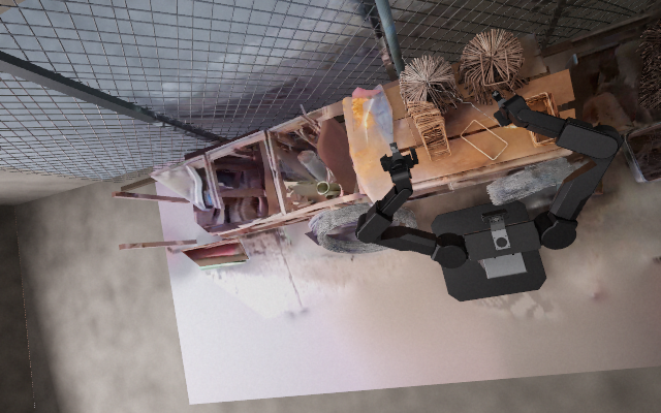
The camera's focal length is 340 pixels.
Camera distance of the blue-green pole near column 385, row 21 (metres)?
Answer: Close to 1.35 metres.
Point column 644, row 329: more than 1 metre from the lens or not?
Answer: yes
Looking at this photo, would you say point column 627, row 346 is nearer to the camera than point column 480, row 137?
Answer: no
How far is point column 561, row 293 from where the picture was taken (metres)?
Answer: Depth: 2.34 metres.
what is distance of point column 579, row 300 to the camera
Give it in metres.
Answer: It's 2.31 metres away.
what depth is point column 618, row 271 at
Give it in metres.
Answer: 2.24 metres from the camera.
